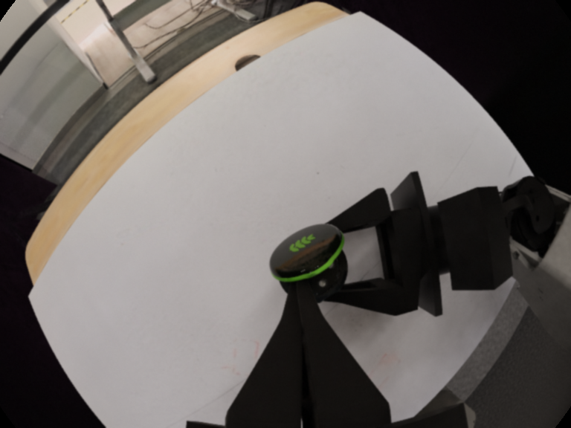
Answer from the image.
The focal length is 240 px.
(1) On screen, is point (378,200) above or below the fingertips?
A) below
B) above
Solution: B
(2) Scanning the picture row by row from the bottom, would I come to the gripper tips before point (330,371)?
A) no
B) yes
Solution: A
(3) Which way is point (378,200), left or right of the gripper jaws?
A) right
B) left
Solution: A
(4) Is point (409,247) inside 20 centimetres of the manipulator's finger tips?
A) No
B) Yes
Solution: B
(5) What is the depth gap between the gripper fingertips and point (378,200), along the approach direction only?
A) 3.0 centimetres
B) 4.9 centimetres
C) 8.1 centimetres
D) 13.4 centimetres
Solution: B
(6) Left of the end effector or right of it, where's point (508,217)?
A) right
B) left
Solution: A
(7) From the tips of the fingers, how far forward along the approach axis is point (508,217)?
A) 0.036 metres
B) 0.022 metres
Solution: B
